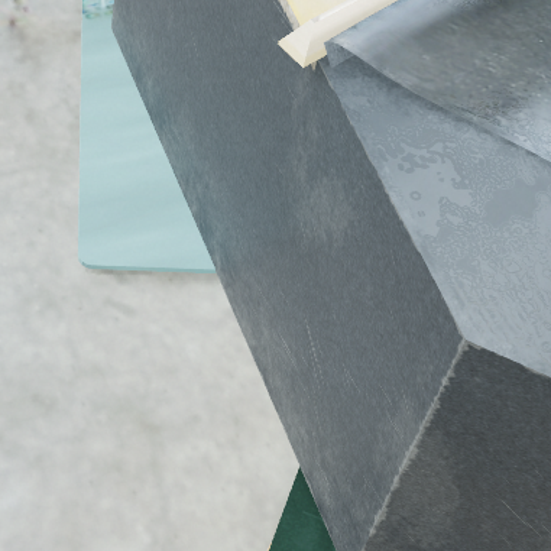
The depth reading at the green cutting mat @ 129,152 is 1.3 m.
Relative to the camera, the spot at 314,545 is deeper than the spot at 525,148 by 0.2 m.
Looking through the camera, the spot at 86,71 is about 1.3 m away.
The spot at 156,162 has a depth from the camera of 1.3 m.
